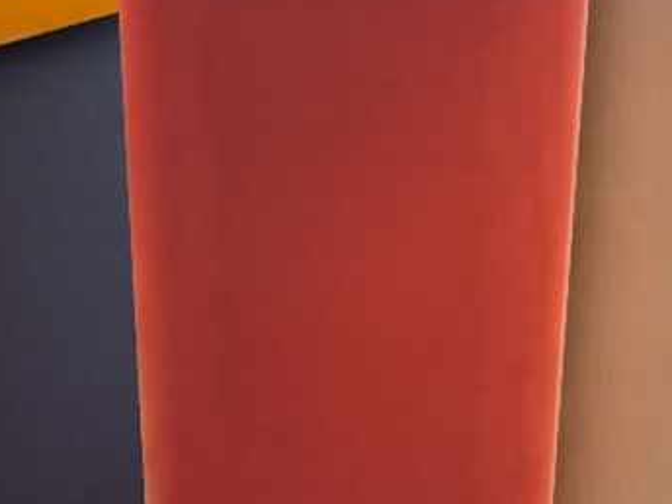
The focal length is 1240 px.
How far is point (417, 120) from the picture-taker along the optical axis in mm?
32

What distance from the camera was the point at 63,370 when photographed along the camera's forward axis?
20.4 cm

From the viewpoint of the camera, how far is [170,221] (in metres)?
0.03

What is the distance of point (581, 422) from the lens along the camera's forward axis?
0.04m

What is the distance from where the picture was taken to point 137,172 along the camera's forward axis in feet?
0.11

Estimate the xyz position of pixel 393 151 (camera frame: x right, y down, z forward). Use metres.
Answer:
(0.002, -0.003, 0.033)

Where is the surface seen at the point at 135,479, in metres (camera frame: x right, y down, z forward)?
(-0.029, 0.034, 0.187)

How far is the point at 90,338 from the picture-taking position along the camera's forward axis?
21.0 cm

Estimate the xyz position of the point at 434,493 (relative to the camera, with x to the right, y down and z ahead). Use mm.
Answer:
(3, 7, 36)

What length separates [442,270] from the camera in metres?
0.03

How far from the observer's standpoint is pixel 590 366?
4.2cm

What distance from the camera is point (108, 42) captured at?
282 millimetres

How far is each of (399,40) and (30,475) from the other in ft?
0.55
